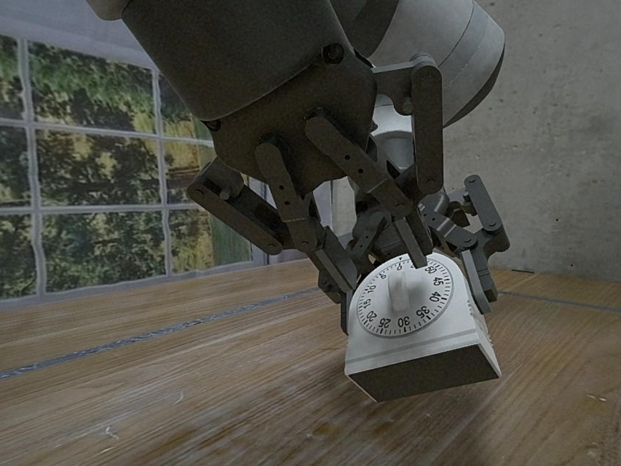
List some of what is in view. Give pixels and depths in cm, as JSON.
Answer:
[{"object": "white timer", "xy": [415, 322], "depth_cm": 22.0}]

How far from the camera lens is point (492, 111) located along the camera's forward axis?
0.87m

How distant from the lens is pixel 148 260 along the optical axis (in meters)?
0.76

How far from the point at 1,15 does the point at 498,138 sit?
3.027 feet

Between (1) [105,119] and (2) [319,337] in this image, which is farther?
(1) [105,119]

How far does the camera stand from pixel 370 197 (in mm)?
327

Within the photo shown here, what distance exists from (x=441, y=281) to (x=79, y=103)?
2.259 feet

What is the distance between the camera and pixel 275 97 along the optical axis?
171 mm

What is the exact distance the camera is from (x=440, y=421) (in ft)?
0.94

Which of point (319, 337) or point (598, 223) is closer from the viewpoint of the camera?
point (319, 337)

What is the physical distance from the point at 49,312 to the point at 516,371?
24.22 inches

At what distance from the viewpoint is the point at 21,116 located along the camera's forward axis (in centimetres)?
62.3

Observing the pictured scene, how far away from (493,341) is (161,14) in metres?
0.45

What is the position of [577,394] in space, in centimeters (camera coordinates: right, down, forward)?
(22.7, 13.7, 32.0)

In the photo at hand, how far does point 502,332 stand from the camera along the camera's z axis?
47.0cm

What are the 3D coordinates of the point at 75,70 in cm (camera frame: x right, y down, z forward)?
(-38.7, -26.8, 67.5)

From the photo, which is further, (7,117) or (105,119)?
(105,119)

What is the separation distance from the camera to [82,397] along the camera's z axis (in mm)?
339
